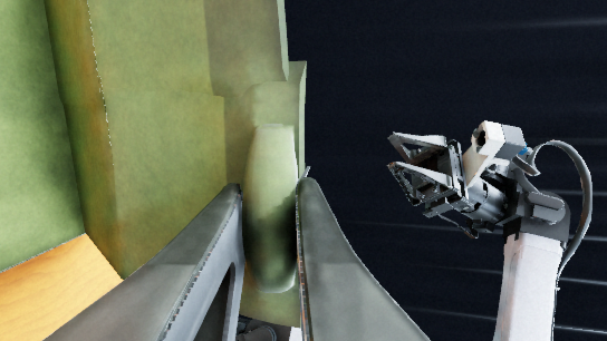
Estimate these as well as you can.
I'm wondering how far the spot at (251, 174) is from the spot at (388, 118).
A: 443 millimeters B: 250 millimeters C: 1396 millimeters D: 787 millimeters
C: 1396 millimeters
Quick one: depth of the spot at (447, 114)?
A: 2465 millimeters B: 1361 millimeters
B: 1361 millimeters
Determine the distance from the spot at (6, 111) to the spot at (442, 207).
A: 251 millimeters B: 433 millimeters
B: 433 millimeters
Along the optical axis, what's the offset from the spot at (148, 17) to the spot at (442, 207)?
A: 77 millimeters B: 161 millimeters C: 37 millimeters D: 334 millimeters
D: 334 millimeters
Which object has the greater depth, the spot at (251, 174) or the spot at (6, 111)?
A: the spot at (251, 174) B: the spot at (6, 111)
B: the spot at (6, 111)
